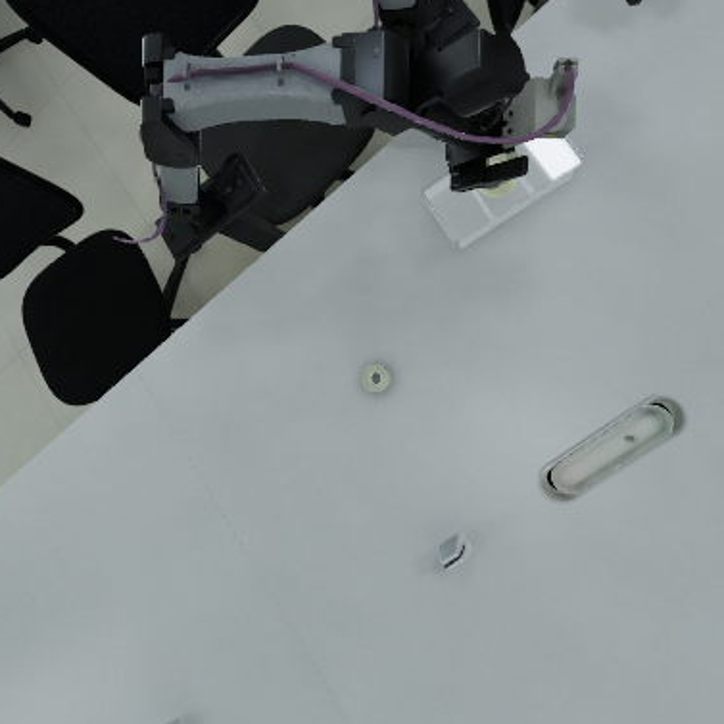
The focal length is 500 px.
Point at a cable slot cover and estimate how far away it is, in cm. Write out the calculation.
Pixel: (630, 444)
Endpoints: (555, 486), (668, 412)
Apparent span = √((668 - 555)² + (486 - 412)²) = 135 px
Real span ≈ 19.4 cm
Distance from the camera = focal length · real span / apparent span = 500 · 19.4 / 135 = 71.9 cm
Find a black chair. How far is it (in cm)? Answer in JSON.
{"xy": [102, 325], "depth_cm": 141.1}
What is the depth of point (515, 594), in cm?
76.3
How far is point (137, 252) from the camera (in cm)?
140.9
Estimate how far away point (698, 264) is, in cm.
71.5
